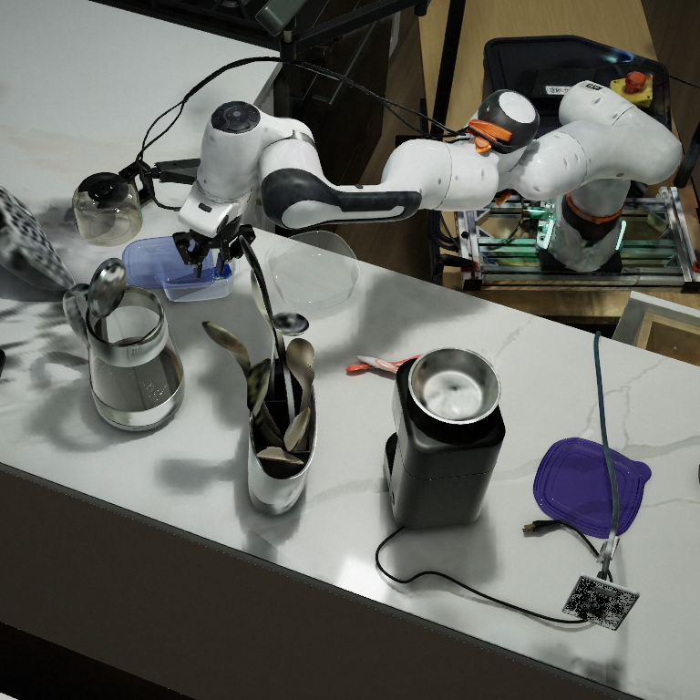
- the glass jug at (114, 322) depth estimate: 174 cm.
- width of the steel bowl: 13 cm.
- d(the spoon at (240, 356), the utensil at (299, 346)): 12 cm.
